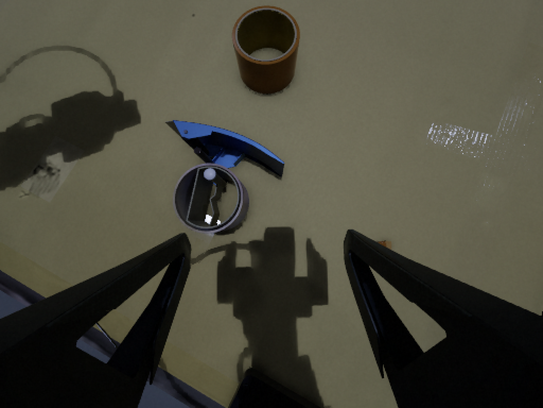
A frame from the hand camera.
Of the pale hollow cylinder at (182, 201) and the blue curved panel at (211, 141), the one with the larger depth is the blue curved panel.
Of point (413, 404) and point (84, 243), the one with the larger depth is point (84, 243).
Of point (496, 283) and point (27, 28), the one with the larger depth is point (27, 28).
